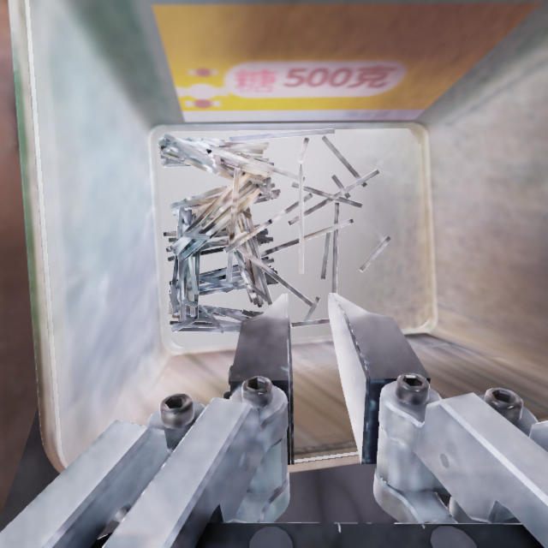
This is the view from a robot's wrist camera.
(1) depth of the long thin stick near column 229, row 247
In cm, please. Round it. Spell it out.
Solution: twenty-one centimetres
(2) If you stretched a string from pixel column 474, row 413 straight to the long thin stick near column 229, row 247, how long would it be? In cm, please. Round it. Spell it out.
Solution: seventeen centimetres
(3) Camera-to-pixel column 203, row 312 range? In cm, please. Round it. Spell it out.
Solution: twenty-two centimetres
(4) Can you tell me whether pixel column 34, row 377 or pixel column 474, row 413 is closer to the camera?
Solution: pixel column 474, row 413
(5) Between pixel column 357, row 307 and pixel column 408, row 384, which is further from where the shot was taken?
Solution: pixel column 357, row 307
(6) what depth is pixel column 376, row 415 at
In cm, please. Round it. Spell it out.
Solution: eight centimetres
